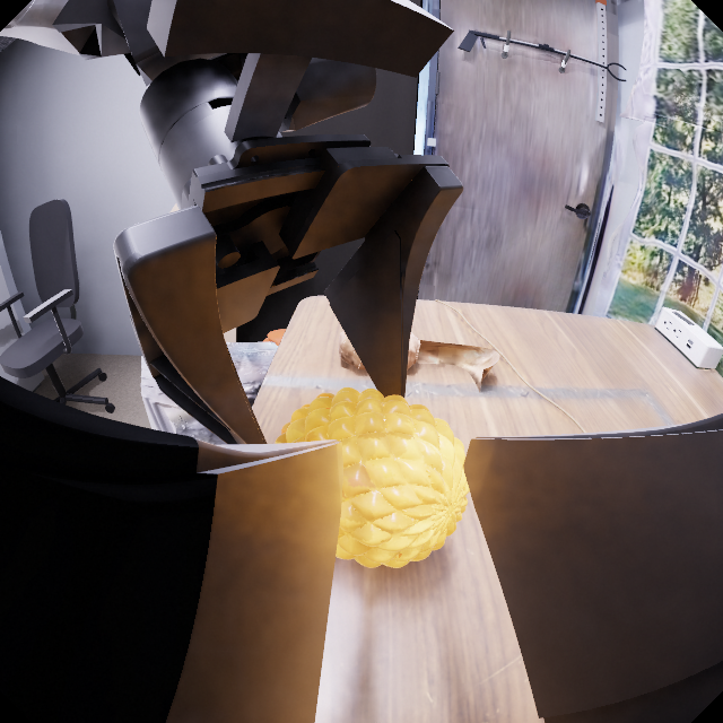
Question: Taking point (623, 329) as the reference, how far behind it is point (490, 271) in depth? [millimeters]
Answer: 1163

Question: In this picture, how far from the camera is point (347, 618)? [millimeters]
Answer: 152

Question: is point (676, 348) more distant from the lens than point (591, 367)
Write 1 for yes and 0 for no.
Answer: 1

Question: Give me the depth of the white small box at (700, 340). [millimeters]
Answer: 356

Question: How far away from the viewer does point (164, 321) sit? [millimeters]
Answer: 71

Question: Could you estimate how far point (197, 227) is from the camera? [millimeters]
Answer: 61

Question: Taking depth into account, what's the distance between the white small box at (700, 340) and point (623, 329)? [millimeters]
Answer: 154

